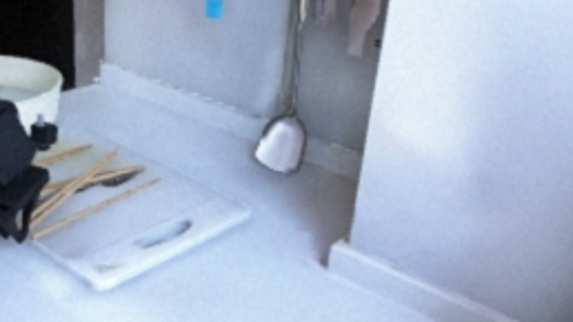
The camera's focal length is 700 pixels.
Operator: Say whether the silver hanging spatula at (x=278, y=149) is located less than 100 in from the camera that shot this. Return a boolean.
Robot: true
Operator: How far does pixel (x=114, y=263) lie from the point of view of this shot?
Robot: 33.6 in
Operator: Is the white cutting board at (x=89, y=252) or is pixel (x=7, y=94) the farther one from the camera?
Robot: pixel (x=7, y=94)
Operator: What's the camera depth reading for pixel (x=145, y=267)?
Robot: 34.1 in
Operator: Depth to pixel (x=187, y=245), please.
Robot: 36.2 in
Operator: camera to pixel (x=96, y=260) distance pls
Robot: 33.6 in
